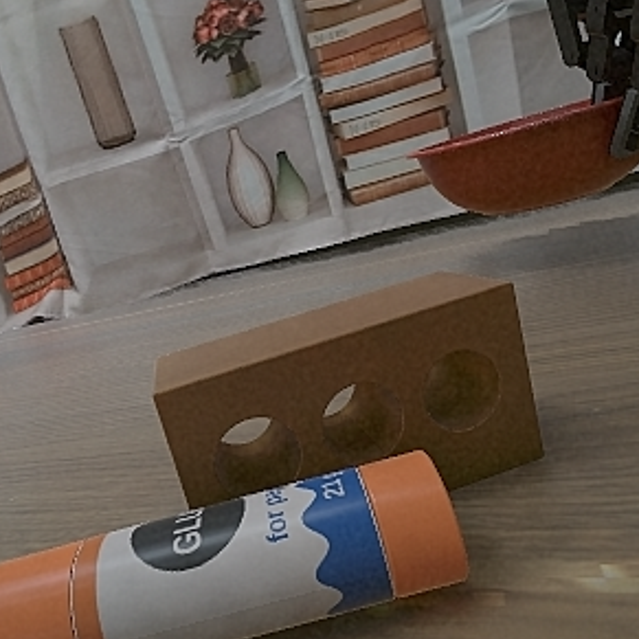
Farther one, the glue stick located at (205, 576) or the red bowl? red bowl
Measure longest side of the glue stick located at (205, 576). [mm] 79
